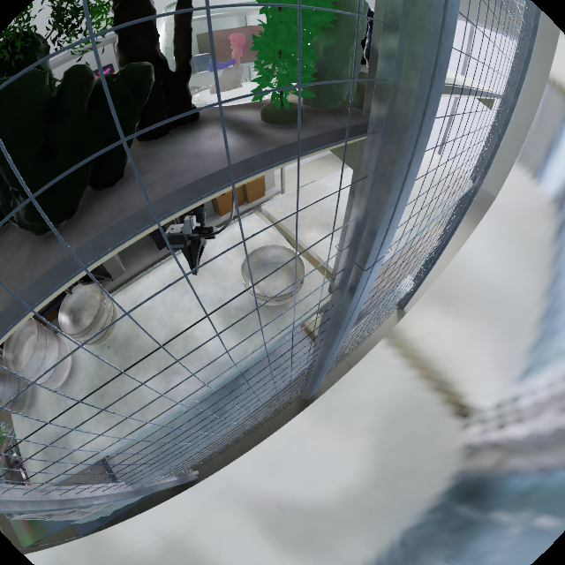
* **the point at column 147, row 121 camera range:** 19.8 cm.
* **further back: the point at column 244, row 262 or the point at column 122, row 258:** The point at column 122, row 258.
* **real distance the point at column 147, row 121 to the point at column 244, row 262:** 34.1 cm.
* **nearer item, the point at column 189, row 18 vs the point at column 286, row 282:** The point at column 189, row 18.
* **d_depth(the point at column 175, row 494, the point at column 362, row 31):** 88.9 cm.
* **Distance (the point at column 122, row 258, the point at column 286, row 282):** 205.0 cm.
